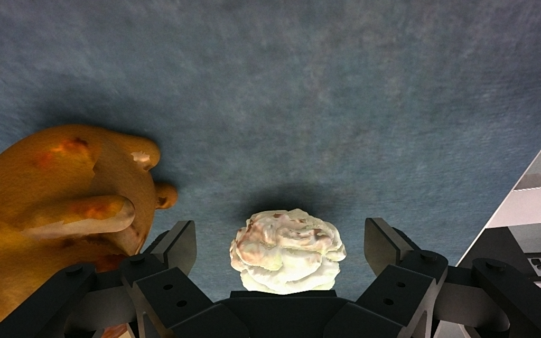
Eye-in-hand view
Question: Quick one: depth of the white ruffled ball at pixel (310, 255)?
A) 272 mm
B) 169 mm
Answer: A)

Question: Which is more close to camera, point (133, 71) or point (448, 245)?
A) point (133, 71)
B) point (448, 245)
Answer: A)

Question: Point (448, 245) and the white ruffled ball at pixel (310, 255): distance?
A) 171 mm
B) 257 mm
Answer: B)

Question: Of point (465, 169) and point (48, 57), which has the smaller depth?
A) point (48, 57)
B) point (465, 169)
Answer: A)

Question: Report the depth value at point (362, 61).
A) 201 mm
B) 98 mm
C) 414 mm
D) 853 mm
Answer: A)

Question: Give me the depth of point (187, 57).
A) 131 mm
B) 199 mm
Answer: B)

Question: How far is point (192, 115) from where the picture was taken?
A) 236 mm
B) 439 mm
Answer: A)

